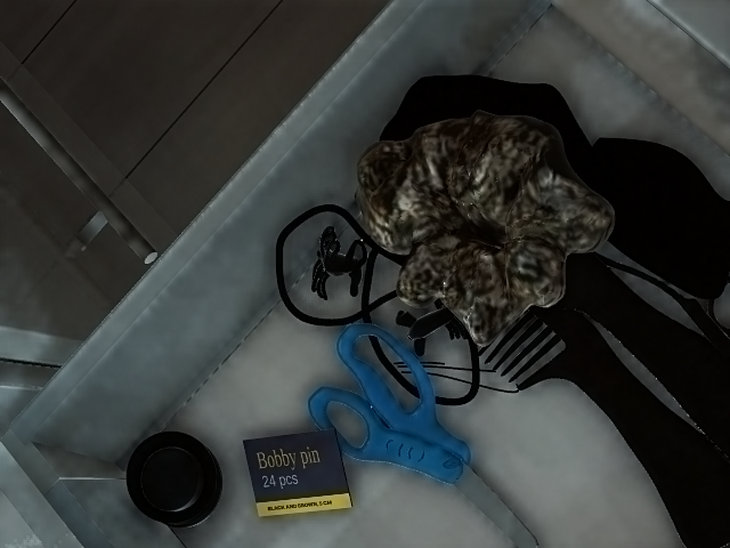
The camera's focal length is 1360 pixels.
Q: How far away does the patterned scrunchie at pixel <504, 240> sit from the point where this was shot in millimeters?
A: 630 millimetres
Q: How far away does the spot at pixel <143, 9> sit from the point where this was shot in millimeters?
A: 1478 millimetres
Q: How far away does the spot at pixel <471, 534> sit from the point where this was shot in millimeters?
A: 638 millimetres
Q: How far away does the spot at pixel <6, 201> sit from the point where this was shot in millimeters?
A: 781 millimetres
